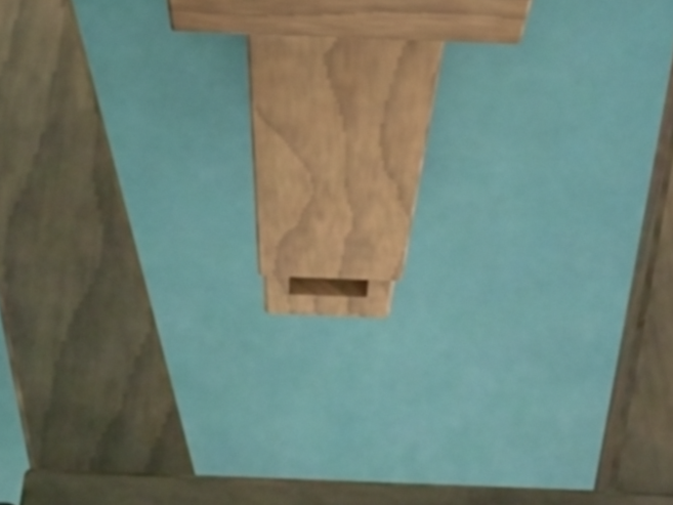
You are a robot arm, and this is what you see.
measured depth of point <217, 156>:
0.238 meters.
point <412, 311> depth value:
0.296 meters.
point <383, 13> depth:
0.138 meters.
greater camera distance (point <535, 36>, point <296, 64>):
Point <535, 36>.
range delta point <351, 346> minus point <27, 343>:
0.204 meters.
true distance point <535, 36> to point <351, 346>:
0.131 meters.
